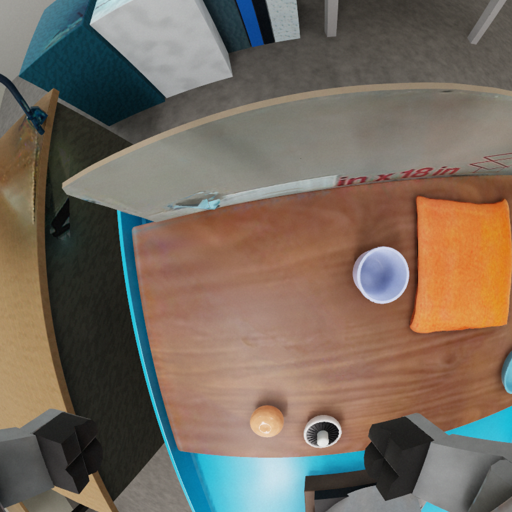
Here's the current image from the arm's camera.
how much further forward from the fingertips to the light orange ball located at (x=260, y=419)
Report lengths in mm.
Approximately 211 mm.
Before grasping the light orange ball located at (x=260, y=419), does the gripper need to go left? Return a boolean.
False
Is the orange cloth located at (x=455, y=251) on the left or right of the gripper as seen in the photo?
Right.
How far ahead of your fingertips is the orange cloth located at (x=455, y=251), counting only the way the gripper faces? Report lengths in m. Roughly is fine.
Approximately 0.17 m.
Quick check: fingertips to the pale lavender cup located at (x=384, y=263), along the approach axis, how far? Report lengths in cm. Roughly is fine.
Approximately 19 cm.
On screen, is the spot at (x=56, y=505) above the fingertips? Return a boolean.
False.
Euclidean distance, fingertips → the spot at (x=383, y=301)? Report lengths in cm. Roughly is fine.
Approximately 20 cm.
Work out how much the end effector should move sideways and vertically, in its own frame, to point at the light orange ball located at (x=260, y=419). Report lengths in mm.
23 mm right, then 115 mm down.
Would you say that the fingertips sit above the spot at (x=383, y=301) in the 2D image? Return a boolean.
False.
